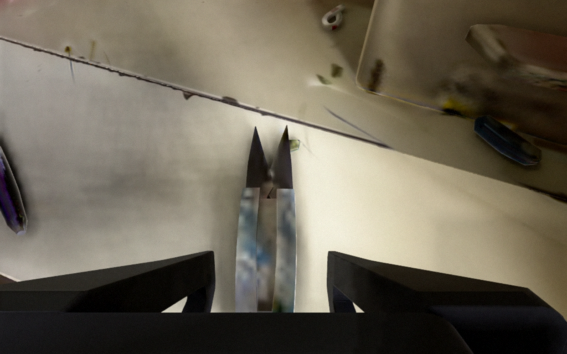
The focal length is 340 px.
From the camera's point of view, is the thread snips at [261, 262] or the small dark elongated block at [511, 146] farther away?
the small dark elongated block
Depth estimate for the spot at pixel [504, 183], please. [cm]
roughly 16.7 cm
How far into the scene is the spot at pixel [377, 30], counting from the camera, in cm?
roughly 17.1 cm
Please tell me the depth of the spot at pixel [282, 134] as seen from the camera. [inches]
roughly 7.3 in
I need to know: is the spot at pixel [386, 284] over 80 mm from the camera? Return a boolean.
false
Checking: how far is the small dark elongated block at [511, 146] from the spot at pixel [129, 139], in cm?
roughly 19.2 cm
